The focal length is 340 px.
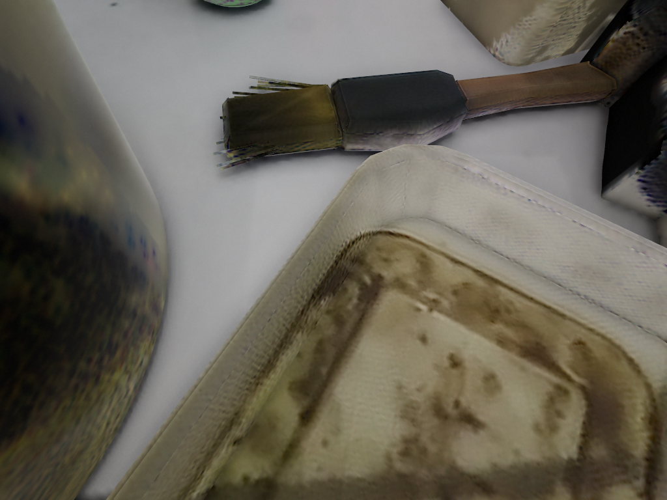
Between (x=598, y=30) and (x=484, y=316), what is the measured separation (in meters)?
0.151

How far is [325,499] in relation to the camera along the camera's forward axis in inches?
2.98

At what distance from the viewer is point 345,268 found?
0.320 ft

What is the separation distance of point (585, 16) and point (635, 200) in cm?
8.1

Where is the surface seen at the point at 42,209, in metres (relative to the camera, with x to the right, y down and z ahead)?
(-0.039, -0.005, 0.046)

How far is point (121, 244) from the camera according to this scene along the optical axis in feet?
0.223

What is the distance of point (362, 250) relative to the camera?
4.07 inches

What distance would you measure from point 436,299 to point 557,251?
0.037 m

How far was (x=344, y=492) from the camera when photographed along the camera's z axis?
0.076 m

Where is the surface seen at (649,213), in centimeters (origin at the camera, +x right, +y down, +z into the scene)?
(11.2, -1.3, 12.0)

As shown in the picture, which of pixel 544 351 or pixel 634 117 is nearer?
pixel 544 351

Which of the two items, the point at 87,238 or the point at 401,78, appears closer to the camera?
the point at 87,238

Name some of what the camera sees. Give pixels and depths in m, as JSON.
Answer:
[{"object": "paint brush", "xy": [413, 111], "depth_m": 0.117}]

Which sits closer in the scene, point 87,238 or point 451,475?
point 87,238

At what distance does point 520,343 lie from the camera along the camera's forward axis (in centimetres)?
9.4

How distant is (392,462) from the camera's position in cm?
8.0

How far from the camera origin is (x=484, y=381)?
8.9 cm
